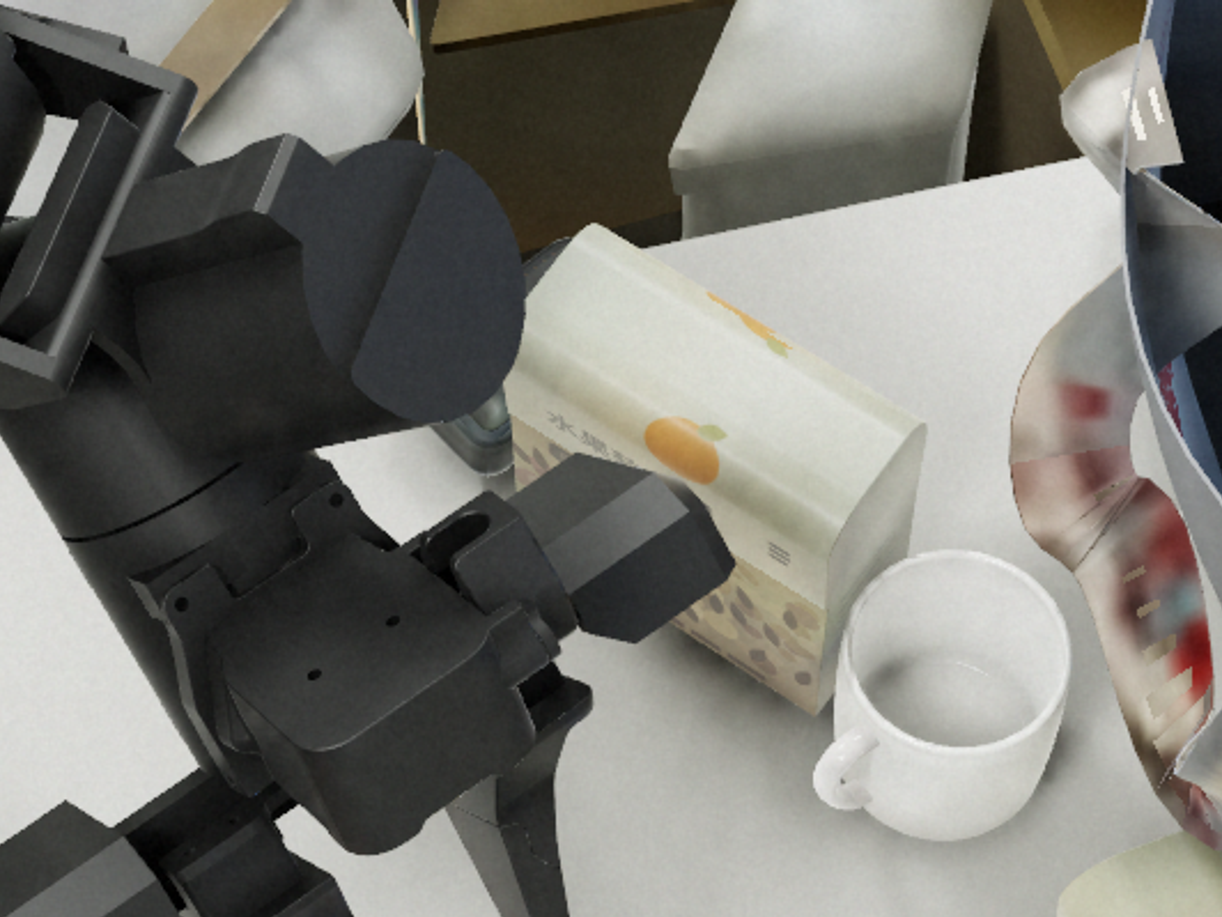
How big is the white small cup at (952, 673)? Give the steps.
True size ≈ 7.9 cm
Edge pixels: (918, 838), (978, 551)
Size in the image = √((978 − 918)² + (838 − 551)²) = 293 px
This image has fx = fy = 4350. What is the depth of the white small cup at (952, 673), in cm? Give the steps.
Distance = focal length × true size ÷ size in the image = 4350 × 7.9 ÷ 293 = 117.3 cm
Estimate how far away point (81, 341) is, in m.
0.868
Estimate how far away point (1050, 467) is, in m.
1.062
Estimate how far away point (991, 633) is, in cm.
116.1
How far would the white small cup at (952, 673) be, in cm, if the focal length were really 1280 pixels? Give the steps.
Distance = focal length × true size ÷ size in the image = 1280 × 7.9 ÷ 293 = 34.5 cm
